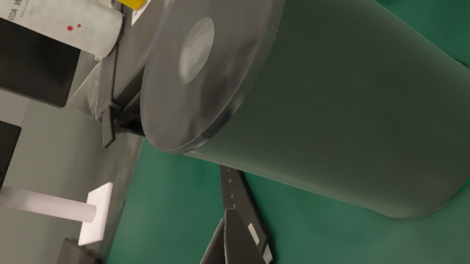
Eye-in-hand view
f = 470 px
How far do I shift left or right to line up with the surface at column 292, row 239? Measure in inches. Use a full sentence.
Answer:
Measured left/right from the fingertips, the surface at column 292, row 239 sits 2.2 in to the right.
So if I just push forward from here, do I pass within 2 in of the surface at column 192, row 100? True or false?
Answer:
true
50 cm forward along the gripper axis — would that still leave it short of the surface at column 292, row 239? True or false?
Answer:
false
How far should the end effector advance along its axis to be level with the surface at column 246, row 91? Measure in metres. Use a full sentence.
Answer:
The fingertips would draw level with the surface at column 246, row 91 after a forward move of 0.093 m.
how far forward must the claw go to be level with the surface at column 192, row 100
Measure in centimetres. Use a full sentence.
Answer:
For the fingertips to be even with the surface at column 192, row 100, the arm must advance 11.7 cm.
